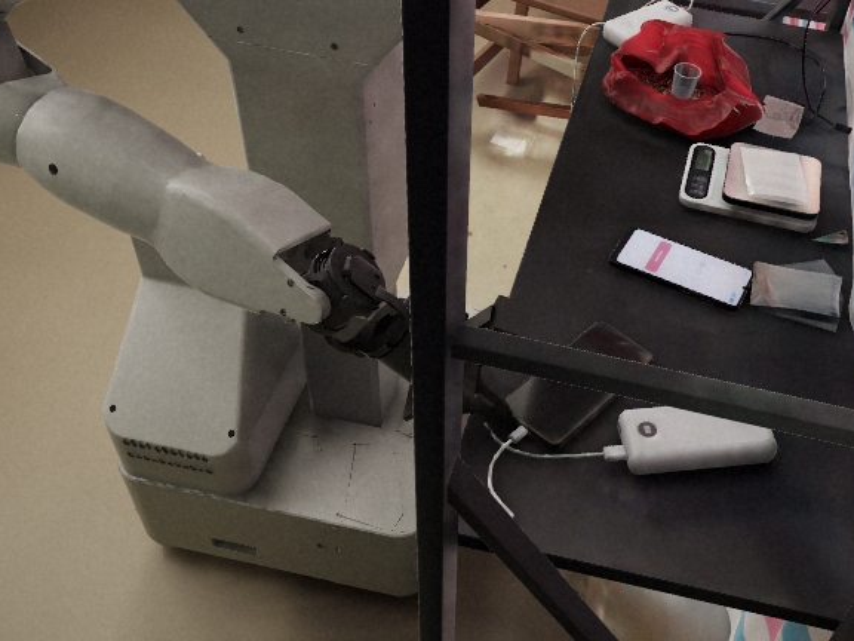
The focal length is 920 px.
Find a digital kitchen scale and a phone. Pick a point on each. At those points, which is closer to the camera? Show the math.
Digital kitchen scale: at (718, 169), depth ≈ 123.2 cm
Phone: at (707, 279), depth ≈ 108.8 cm
Depths: 108.8 < 123.2
Answer: phone
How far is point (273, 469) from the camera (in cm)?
143.1
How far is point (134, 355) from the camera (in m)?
1.351
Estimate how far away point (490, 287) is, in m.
2.093
